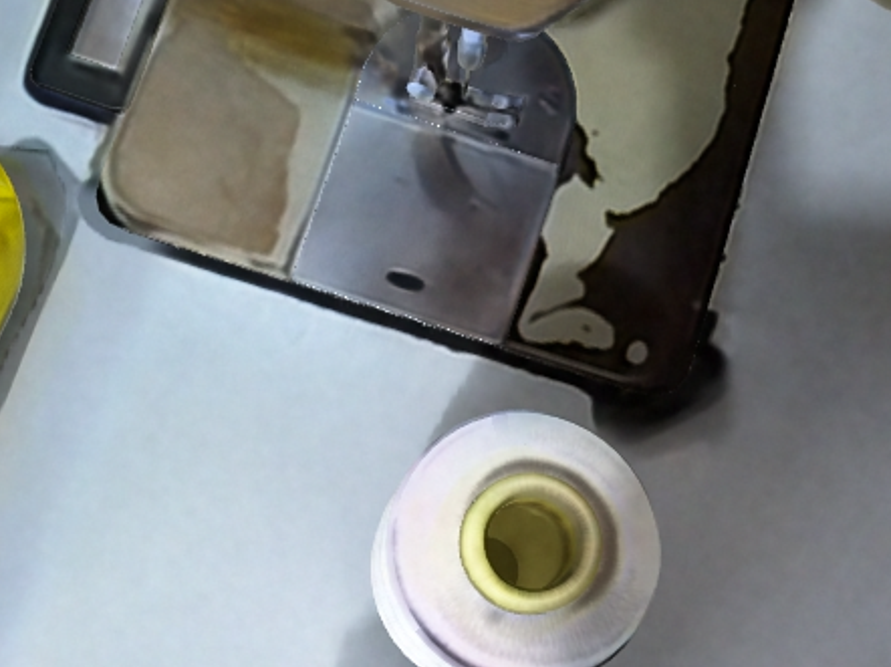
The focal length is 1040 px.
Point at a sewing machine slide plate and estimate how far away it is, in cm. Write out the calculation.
Location: (371, 240)
Edges: (322, 189), (531, 256)
Size in the image = √((531 − 322)² + (256 − 189)²) = 219 px
Real size ≈ 6.3 cm
Distance = focal length × real size ÷ size in the image = 1040 × 6.3 ÷ 219 = 29.9 cm
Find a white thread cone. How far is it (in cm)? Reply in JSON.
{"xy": [438, 577], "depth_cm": 17.8}
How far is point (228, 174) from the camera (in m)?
0.298
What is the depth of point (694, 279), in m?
0.300
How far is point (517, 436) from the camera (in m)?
0.184
